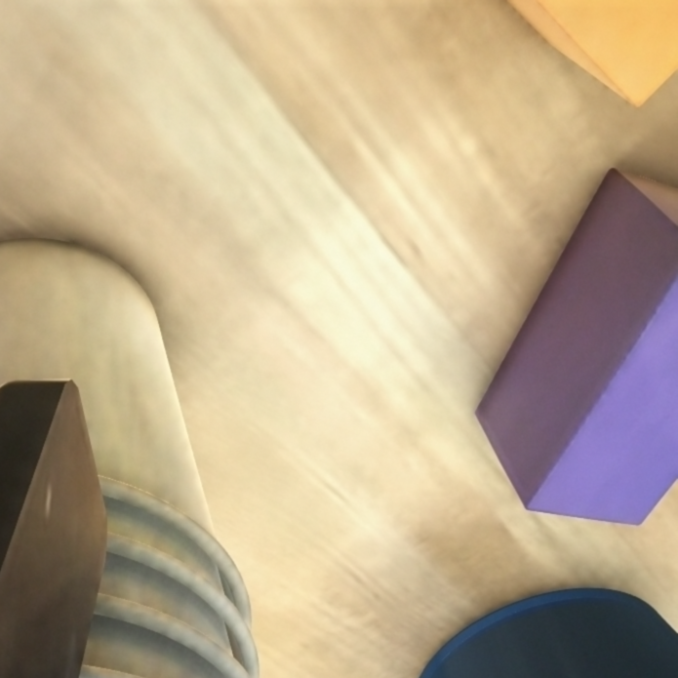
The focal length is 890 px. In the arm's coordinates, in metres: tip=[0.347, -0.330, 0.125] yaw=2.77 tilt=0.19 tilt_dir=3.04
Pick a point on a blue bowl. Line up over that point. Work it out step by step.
Blue bowl: at (638, 650)
Spot straight below the gripper: (250, 59)
Error right in the image ≈ 0.110 m
Error up in the image ≈ -0.176 m
Image right, in the arm's axes = (cos(yaw), sin(yaw)) = (cos(2.77), sin(2.77)) = (-0.932, 0.363)
Image up, in the arm's axes = (-sin(yaw), cos(yaw)) = (-0.363, -0.932)
Move = error right × image right + error up × image up = 0.110 × (-0.932, 0.363) + (-0.176) × (-0.363, -0.932) = (-0.039, 0.204) m
New position = tip + move = (0.347, -0.330) + (-0.039, 0.204) = (0.308, -0.126) m
Distance to move = √((-0.039)² + 0.204²) = 0.208 m
Lined up already (within 0.02 m)? 0.208 ≥ 0.02, so no
